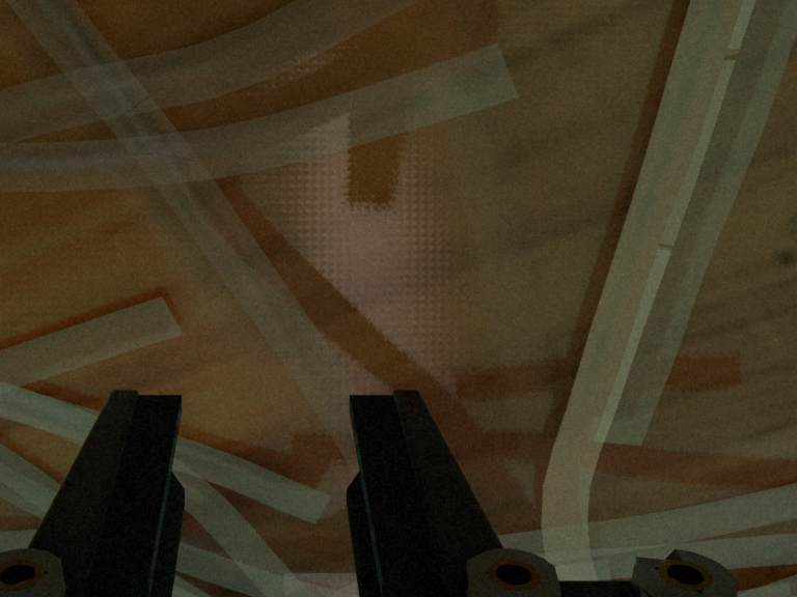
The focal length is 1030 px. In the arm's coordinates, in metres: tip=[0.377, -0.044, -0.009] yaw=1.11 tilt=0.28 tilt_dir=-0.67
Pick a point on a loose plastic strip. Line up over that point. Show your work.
Loose plastic strip: at (704, 45)
Going straight down, the gripper lands at: (278, 307)
Error right in the image ≈ 0.075 m
Error up in the image ≈ 0.057 m
Image right, in the arm's axes = (cos(yaw), sin(yaw)) = (cos(1.11), sin(1.11)) = (0.445, 0.896)
Image up, in the arm's axes = (-sin(yaw), cos(yaw)) = (-0.896, 0.445)
Move = error right · image right + error up · image up = 0.075 · (0.445, 0.896) + 0.057 · (-0.896, 0.445) = (-0.018, 0.093) m
Target = tip + move = (0.377, -0.044) + (-0.018, 0.093) = (0.359, 0.049) m
Length of the move = √((-0.018)² + 0.093²) = 0.095 m
Lined up already (within 0.02 m)? 0.095 ≥ 0.02, so no
